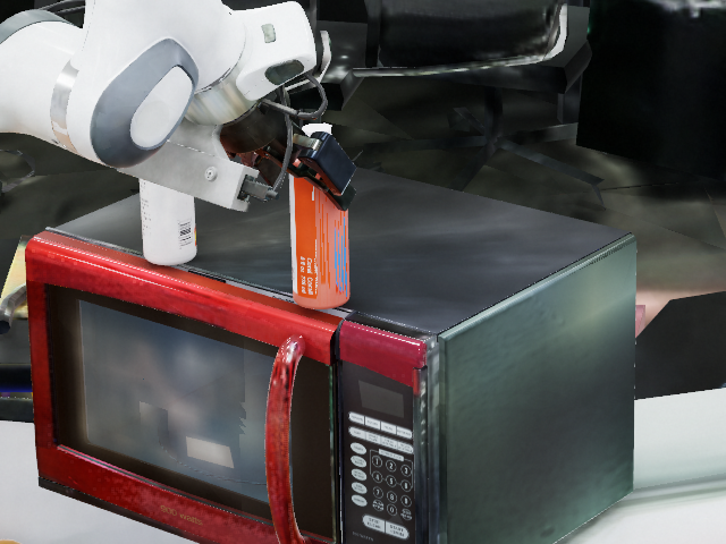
Q: How far does the camera sit from pixel (706, 409)? Answer in feet. Leave out the unit.
A: 9.8
Q: Guess how far pixel (248, 135) is from the lens. Answer in feet. Leave out the unit.
A: 7.8
Q: Which is the far one, pixel (231, 263) or pixel (11, 428)?
A: pixel (11, 428)
Q: distance pixel (495, 354) and pixel (248, 135)
Answer in feet. Leave out the unit.
A: 1.1
Q: If you measured straight from pixel (533, 396) to pixel (7, 110) with a ruler, what would you get? Answer in feet. Leave out the unit.
A: 1.9
Q: the camera and pixel (7, 110) more than 20 feet apart?
A: No
Q: depth from camera for pixel (533, 396)
Answer in feet. Leave out the unit.
A: 8.6
